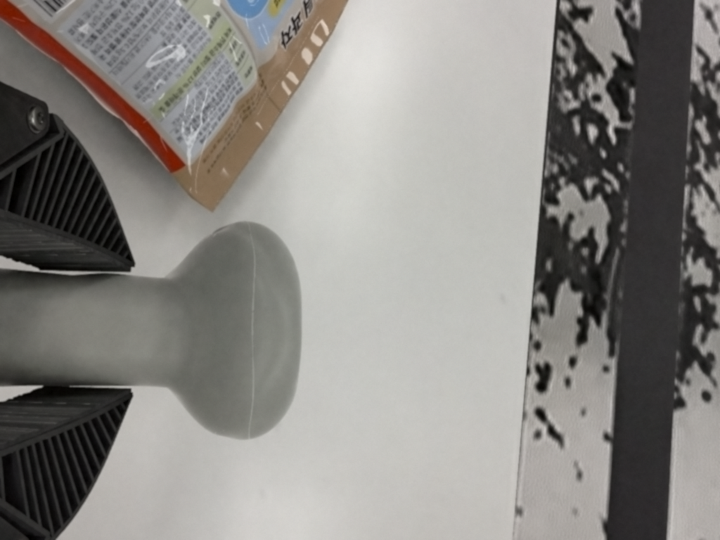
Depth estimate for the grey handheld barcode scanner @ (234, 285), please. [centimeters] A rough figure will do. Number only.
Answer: 18
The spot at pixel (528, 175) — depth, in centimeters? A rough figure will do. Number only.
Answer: 56
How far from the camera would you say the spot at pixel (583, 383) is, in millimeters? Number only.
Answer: 1898
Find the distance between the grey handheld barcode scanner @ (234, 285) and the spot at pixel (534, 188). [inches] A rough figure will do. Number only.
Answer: 16
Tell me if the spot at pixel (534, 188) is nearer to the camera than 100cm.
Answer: Yes
